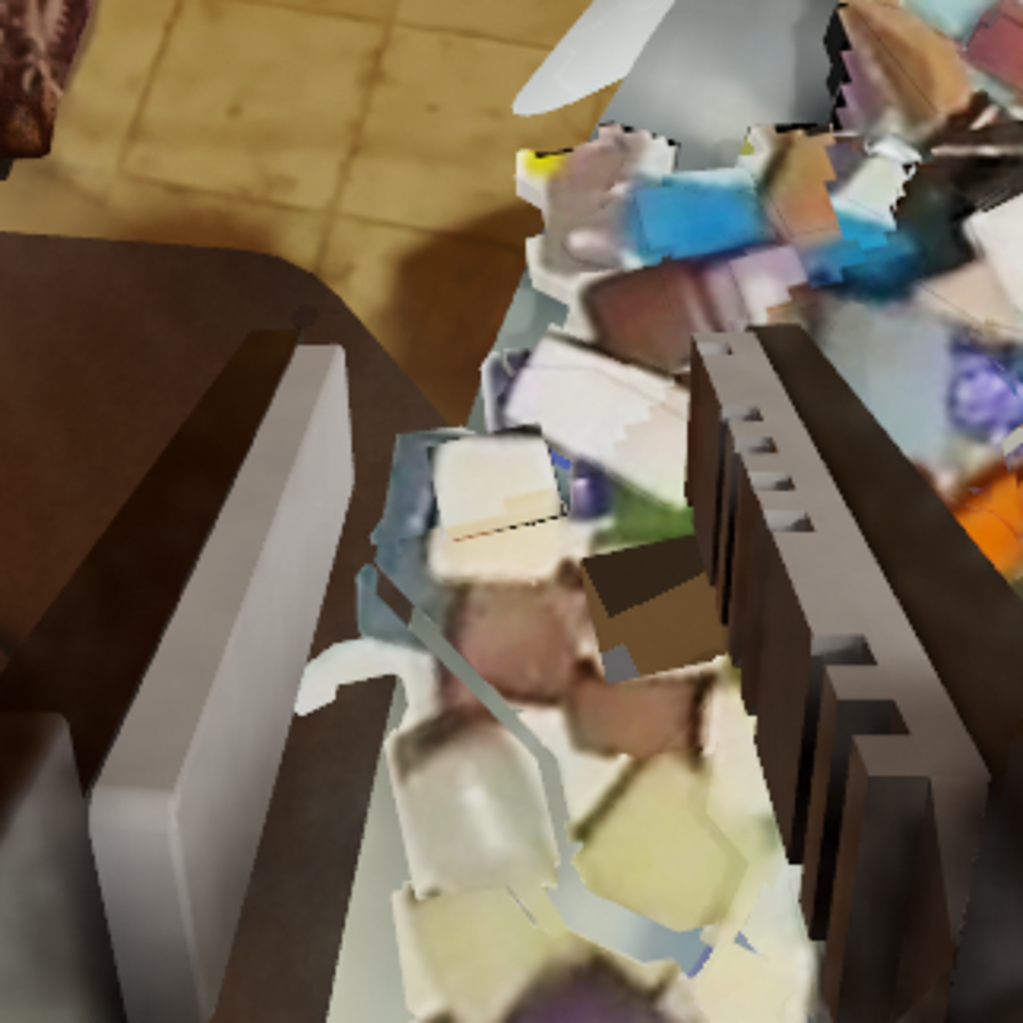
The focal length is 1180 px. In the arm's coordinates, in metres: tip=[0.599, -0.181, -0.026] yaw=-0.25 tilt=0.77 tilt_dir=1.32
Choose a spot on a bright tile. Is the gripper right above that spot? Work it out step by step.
Bright tile: at (663, 207)
Where the gripper would land: (523, 533)
Offset right in the image ≈ 0.015 m
Offset up in the image ≈ 0.035 m
Image right, in the arm's axes = (cos(yaw), sin(yaw)) = (cos(-0.25), sin(-0.25)) = (0.969, -0.247)
Image up, in the arm's axes = (-sin(yaw), cos(yaw)) = (0.247, 0.969)
Move = offset right · image right + offset up · image up = 0.015 · (0.969, -0.247) + 0.035 · (0.247, 0.969) = (0.023, 0.030) m
Target = tip + move = (0.599, -0.181) + (0.023, 0.030) = (0.622, -0.151) m
Length of the move = √(0.023² + 0.030²) = 0.038 m
Lined up (within 0.02 m)? 0.038 ≥ 0.02, so no
